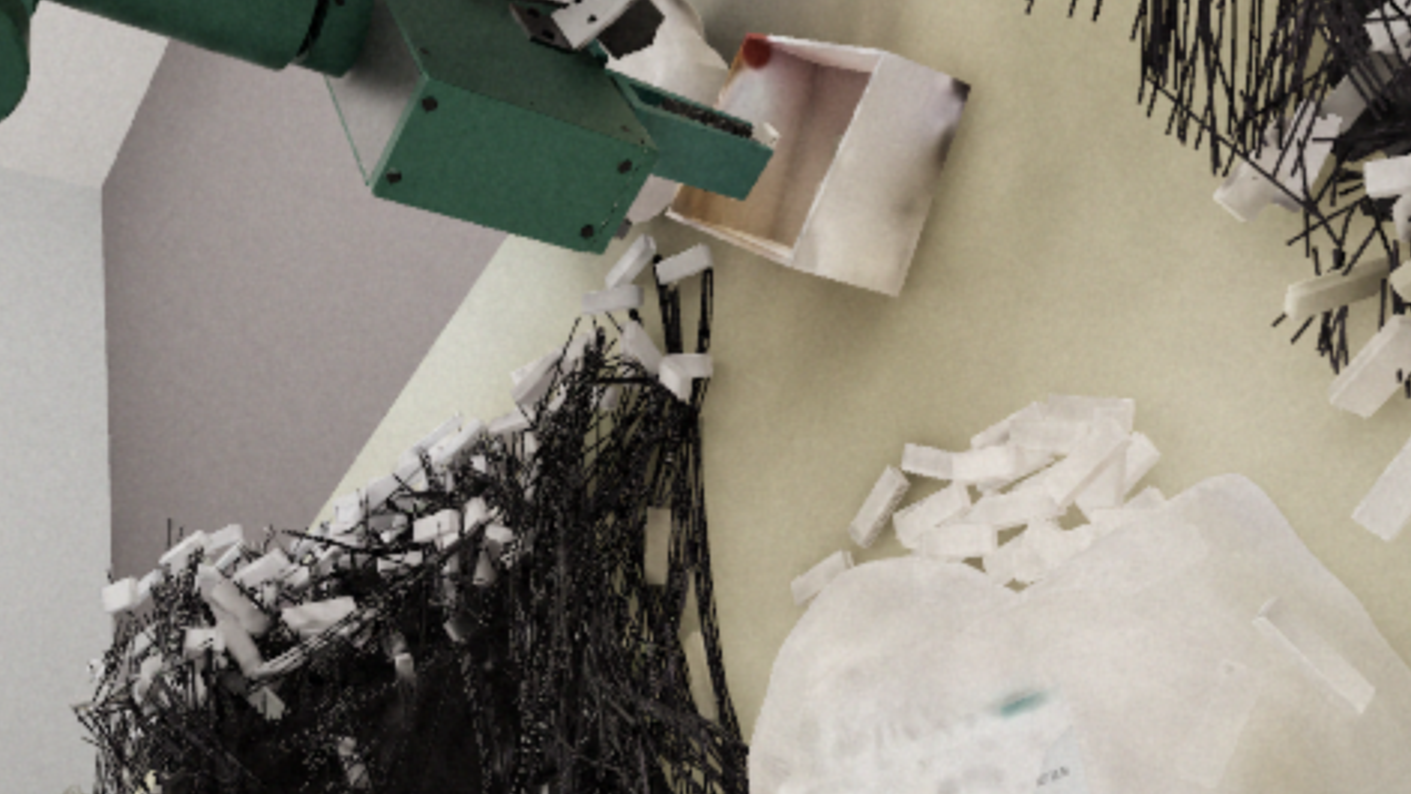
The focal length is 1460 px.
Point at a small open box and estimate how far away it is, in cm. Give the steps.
Pixel: (867, 214)
Edge pixels: (779, 263), (854, 48)
Size in the image = √((854 − 779)² + (263 − 48)²) = 228 px
Real size ≈ 9.1 cm
Distance = focal length × real size / size in the image = 1460 × 9.1 / 228 = 58.3 cm
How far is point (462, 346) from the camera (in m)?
0.883
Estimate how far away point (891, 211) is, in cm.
56.8
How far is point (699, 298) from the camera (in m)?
0.692
